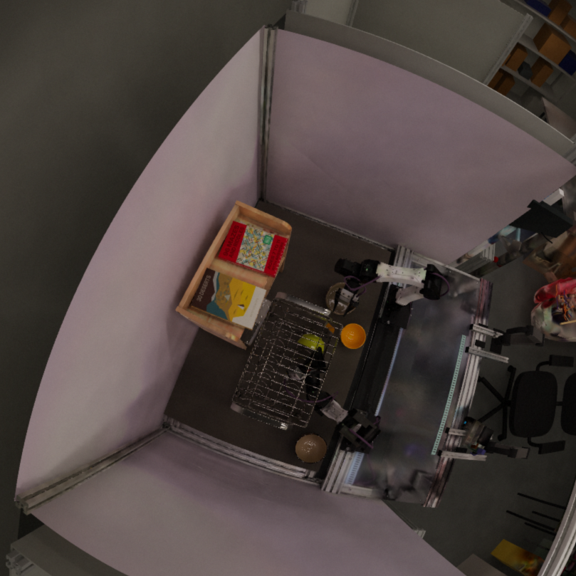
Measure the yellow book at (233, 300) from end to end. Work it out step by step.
Physical size ≈ 20.0 cm
Opposite edges: (197, 287), (259, 310)
Apparent size = √((259 − 197)² + (310 − 287)²) = 66 px
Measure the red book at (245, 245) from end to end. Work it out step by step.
Physical size ≈ 18.8 cm
Opposite edges: (225, 239), (281, 258)
Apparent size = √((281 − 225)² + (258 − 239)²) = 59 px
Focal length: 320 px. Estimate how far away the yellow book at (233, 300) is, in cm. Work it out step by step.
Distance = focal length × physical size ÷ apparent size = 320 × 20.0 ÷ 66 = 97.0 cm
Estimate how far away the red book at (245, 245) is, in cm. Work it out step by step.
Distance = focal length × physical size ÷ apparent size = 320 × 18.8 ÷ 59 = 102.0 cm
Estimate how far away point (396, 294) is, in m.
1.319
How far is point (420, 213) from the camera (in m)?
1.299
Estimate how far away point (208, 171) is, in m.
0.848
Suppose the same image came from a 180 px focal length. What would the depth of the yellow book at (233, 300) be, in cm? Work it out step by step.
Distance = focal length × physical size ÷ apparent size = 180 × 20.0 ÷ 66 = 54.5 cm
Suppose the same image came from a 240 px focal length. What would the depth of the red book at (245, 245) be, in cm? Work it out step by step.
Distance = focal length × physical size ÷ apparent size = 240 × 18.8 ÷ 59 = 76.5 cm
